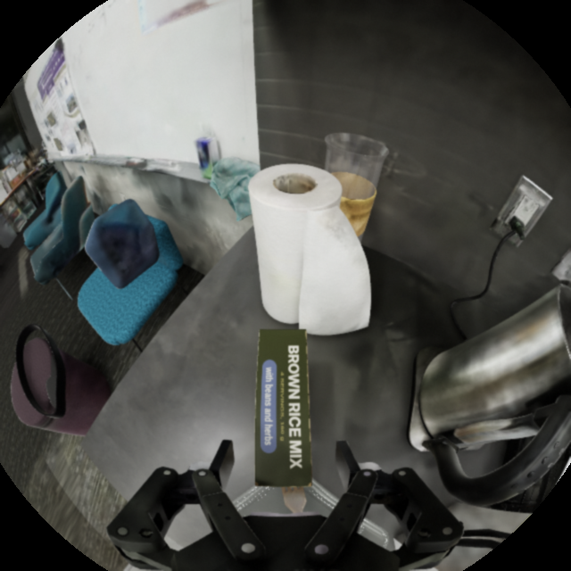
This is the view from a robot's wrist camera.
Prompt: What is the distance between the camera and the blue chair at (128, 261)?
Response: 617 mm

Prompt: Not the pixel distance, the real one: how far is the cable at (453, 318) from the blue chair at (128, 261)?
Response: 863 mm

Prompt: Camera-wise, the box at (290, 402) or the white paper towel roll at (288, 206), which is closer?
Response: the box

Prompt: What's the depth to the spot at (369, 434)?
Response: 251 mm

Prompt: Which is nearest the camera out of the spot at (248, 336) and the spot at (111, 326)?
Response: the spot at (248, 336)

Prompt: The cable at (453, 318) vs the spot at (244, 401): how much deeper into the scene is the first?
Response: 61 mm

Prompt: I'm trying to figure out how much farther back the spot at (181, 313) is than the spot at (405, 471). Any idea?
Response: 272 mm

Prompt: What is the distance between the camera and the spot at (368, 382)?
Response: 294 mm

